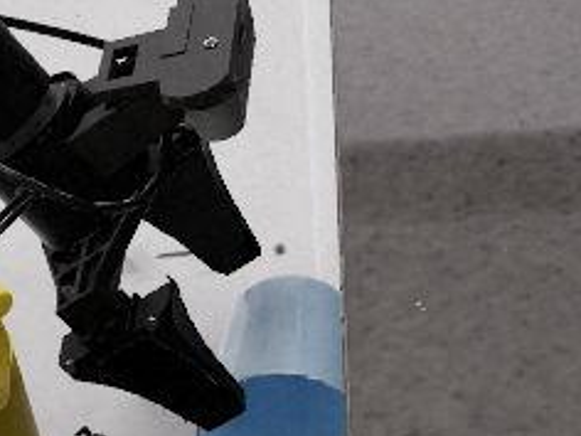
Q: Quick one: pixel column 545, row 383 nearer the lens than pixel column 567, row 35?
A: yep
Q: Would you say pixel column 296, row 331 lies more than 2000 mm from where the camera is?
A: nope
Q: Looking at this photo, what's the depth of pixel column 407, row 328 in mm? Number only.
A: 919
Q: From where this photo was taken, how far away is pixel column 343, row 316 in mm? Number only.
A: 929
